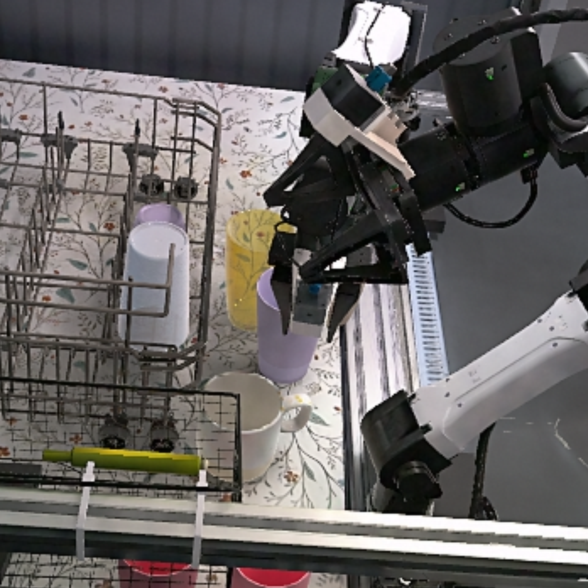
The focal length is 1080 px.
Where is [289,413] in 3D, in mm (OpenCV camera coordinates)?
(-5, 140, 1269)

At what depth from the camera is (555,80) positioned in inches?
32.58

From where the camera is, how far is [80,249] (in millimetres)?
1451

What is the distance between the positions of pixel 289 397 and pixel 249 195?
1.609 ft

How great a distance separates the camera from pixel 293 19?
177.6 centimetres

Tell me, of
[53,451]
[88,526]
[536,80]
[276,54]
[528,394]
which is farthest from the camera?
[276,54]

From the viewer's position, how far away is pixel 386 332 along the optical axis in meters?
1.394

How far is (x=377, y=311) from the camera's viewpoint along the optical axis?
1.434 metres

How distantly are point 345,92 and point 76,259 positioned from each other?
0.761 m

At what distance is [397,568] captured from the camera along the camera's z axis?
2.263 ft

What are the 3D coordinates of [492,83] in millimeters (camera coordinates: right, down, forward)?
(141, -150, 765)

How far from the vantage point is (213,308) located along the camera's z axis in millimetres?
1392

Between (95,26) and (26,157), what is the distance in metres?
0.321

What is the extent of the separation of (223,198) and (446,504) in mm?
605

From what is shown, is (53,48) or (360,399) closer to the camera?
(360,399)

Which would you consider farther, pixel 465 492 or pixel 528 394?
pixel 465 492

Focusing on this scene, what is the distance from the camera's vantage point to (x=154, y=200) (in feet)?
5.084
